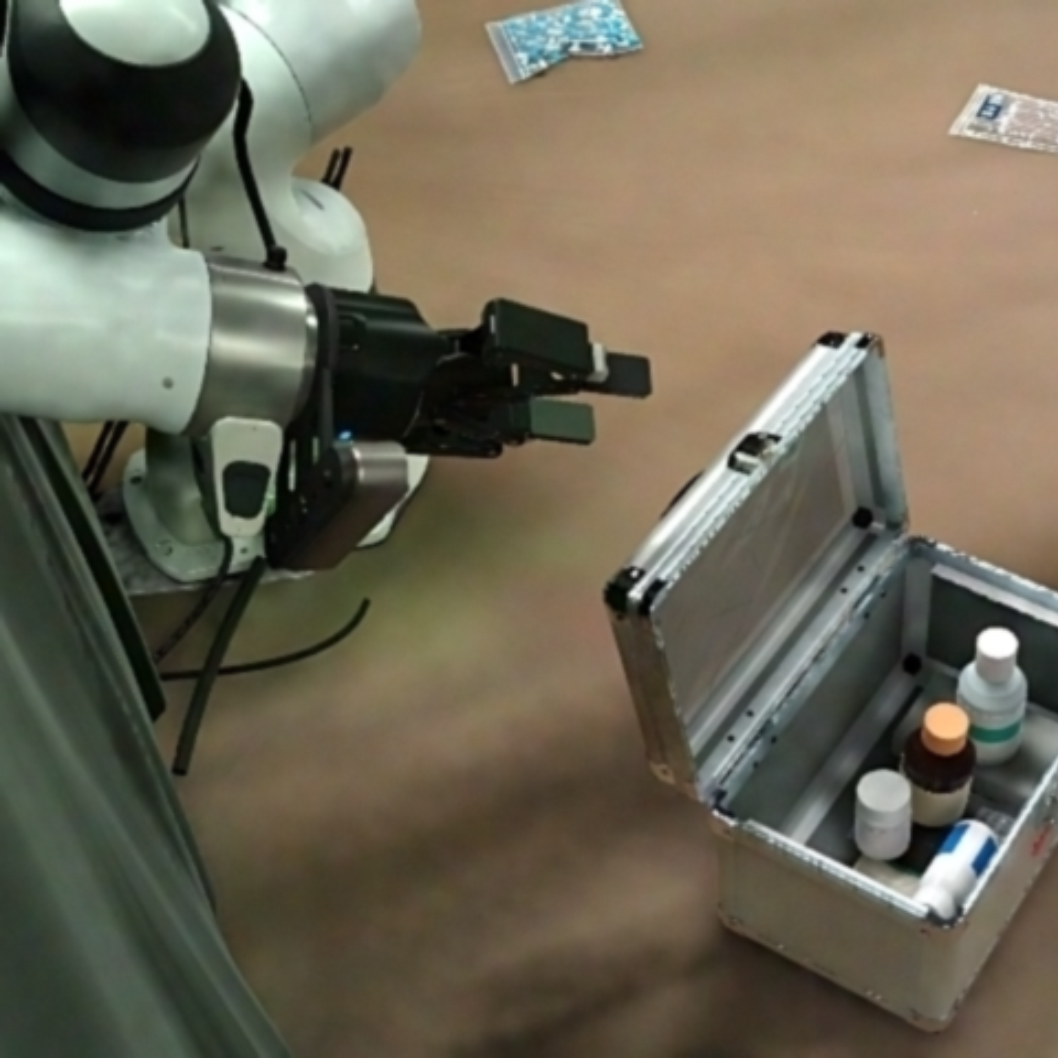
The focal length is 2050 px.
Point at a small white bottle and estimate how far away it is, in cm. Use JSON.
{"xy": [876, 787], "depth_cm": 124.1}
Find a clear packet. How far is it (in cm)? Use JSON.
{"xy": [1041, 115], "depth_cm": 179.6}
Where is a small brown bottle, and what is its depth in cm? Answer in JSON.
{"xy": [931, 803], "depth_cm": 124.9}
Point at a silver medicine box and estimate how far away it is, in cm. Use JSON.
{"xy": [691, 662], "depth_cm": 116.7}
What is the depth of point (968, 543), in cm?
146.3
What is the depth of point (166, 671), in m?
1.401
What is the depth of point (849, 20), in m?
1.921
